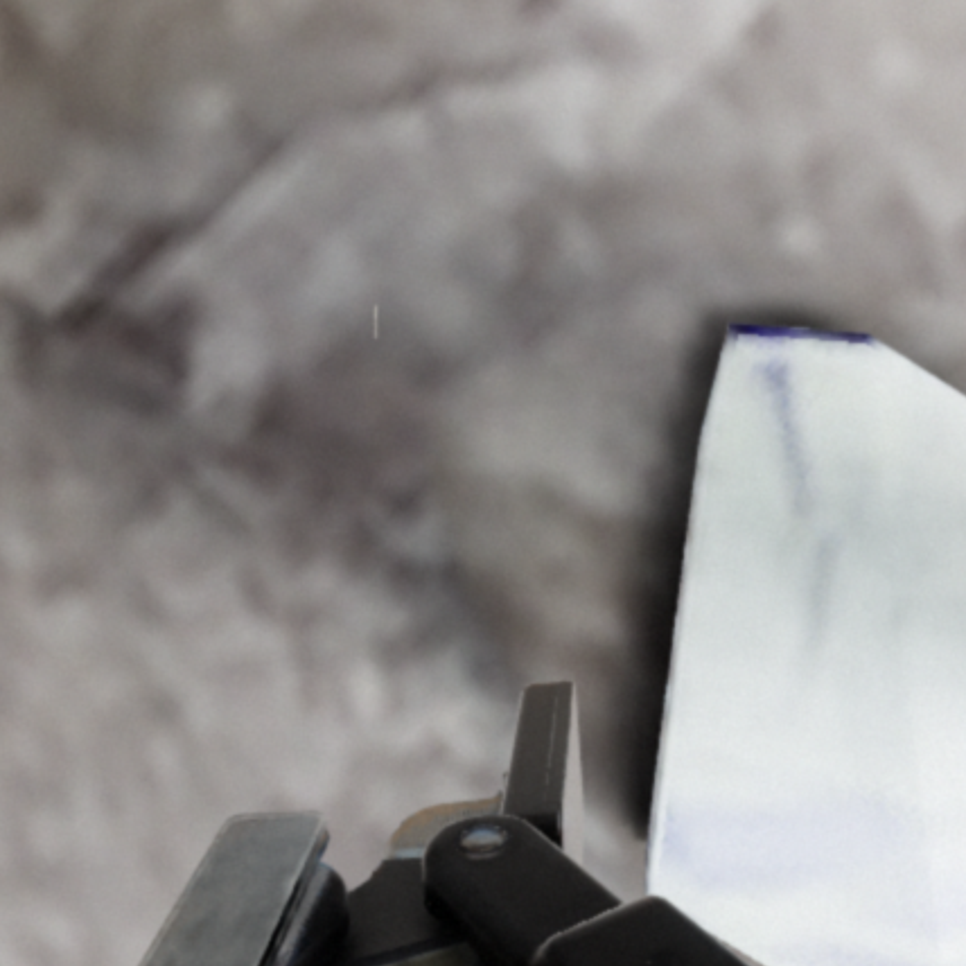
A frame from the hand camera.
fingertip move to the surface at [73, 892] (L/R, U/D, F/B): Left 117 mm, down 35 mm and forward 7 mm.
